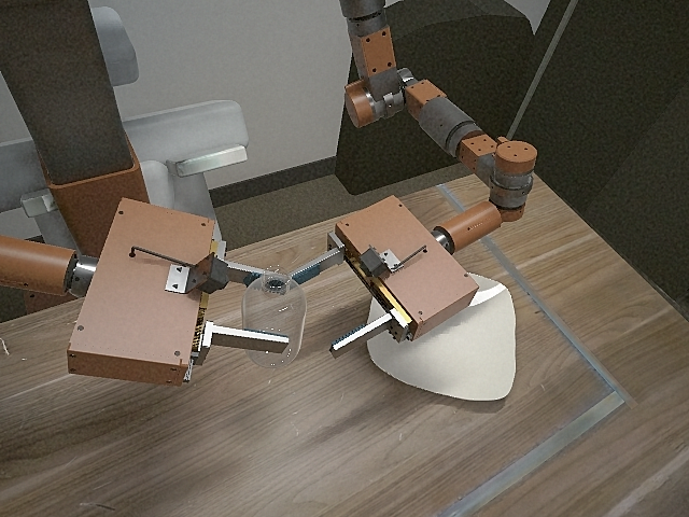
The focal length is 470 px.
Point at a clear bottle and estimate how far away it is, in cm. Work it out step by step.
Location: (257, 304)
Edge pixels: (242, 317), (305, 317)
Span in pixels = 305 - 242 = 63 px
Real span ~ 5.8 cm
Distance = focal length * real span / span in pixels = 470 * 5.8 / 63 = 43.3 cm
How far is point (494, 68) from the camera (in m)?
1.916
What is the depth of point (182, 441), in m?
0.554
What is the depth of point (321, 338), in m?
0.662
